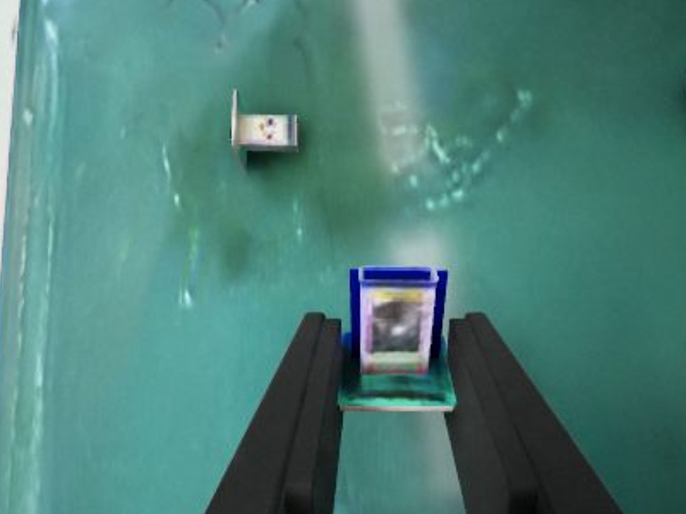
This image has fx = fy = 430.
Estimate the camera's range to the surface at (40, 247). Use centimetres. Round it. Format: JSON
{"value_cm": 20}
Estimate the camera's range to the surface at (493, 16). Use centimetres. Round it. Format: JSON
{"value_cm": 15}
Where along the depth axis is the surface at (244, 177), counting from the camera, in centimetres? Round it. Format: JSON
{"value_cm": 17}
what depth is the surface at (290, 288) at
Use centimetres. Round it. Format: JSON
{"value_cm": 15}
